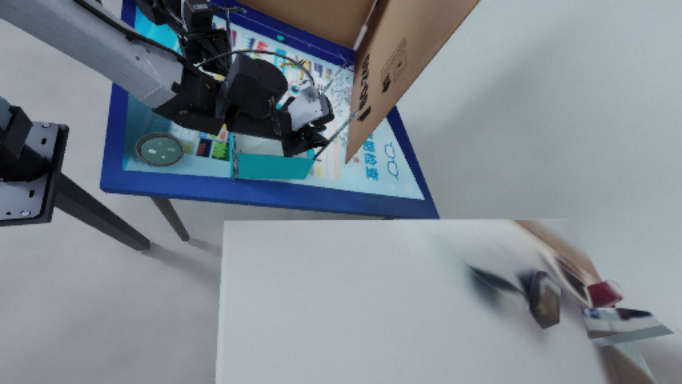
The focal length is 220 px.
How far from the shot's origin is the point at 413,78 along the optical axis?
488mm

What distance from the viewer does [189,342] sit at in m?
0.96

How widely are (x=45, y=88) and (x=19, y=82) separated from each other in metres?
0.09

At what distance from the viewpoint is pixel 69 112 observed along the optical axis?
1.10 metres

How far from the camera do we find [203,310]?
1023 millimetres

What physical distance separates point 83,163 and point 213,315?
0.94m

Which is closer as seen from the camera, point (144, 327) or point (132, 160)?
point (132, 160)

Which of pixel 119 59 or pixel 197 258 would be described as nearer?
pixel 119 59

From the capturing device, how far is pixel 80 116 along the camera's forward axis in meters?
1.11

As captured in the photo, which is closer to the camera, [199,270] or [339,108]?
[339,108]

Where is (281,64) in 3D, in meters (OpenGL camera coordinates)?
(-0.216, 0.464, -0.806)

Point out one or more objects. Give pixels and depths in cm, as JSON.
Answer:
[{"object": "shallow round container", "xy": [173, 150], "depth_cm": 54.0}]

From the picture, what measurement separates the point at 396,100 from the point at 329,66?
54.4cm

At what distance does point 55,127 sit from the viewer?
44.5 centimetres

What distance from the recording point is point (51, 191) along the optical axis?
0.41 meters

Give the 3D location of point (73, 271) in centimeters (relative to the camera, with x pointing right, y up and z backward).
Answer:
(-108.2, -32.1, -89.5)

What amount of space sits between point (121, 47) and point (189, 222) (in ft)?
3.61

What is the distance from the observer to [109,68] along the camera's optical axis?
24.2 centimetres
